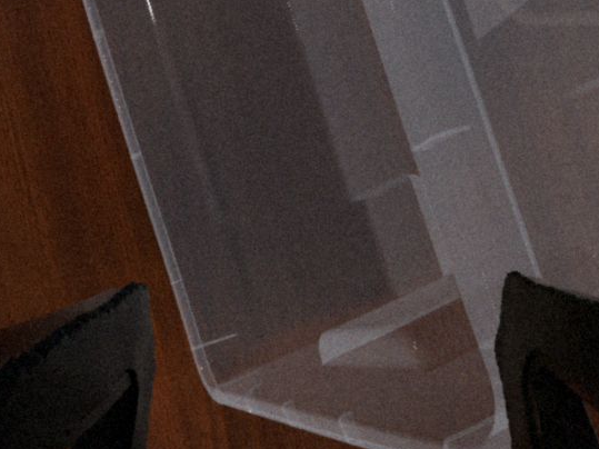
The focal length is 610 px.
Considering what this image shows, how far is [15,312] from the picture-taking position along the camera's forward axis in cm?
34.1

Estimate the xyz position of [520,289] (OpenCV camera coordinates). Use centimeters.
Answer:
(2.9, 0.9, 8.2)

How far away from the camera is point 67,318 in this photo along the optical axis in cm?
6.0

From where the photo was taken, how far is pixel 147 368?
8.1 centimetres

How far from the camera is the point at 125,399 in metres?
0.074

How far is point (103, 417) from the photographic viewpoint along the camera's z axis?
2.90 inches

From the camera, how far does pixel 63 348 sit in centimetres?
4.8

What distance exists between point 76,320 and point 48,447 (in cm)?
1.3

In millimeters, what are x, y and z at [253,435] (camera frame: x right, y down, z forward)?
(-28, 129, 365)

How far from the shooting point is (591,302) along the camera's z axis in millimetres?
63

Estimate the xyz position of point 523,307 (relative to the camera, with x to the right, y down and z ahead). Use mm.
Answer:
(29, 11, 81)

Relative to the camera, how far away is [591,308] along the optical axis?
0.063m

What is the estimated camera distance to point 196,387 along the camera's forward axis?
1.182 feet
